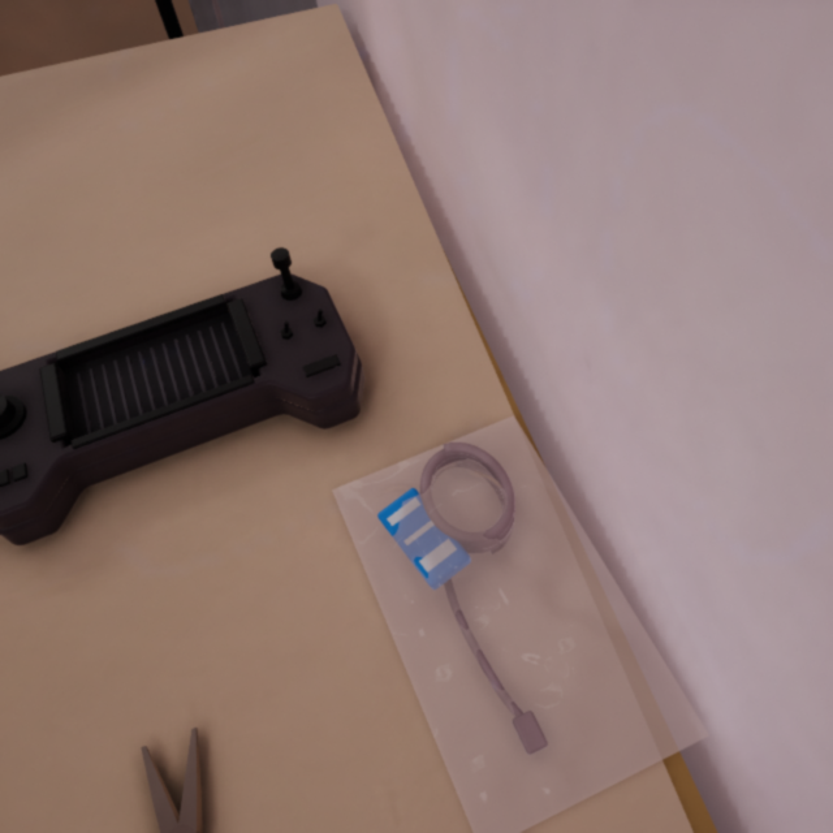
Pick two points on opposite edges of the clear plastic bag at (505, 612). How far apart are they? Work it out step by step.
Real span ≈ 17.3 cm
Opposite edges: (425, 451), (596, 793)
Apparent span = √((596 − 425)² + (793 − 451)²) = 382 px
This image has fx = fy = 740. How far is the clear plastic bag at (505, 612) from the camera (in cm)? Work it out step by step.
Distance = focal length × real span / apparent span = 740 × 17.3 / 382 = 33.5 cm
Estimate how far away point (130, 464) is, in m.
0.408
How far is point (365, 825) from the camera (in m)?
0.312
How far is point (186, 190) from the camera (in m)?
0.544
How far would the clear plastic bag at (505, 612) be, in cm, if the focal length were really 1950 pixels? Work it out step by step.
Distance = focal length × real span / apparent span = 1950 × 17.3 / 382 = 88.3 cm
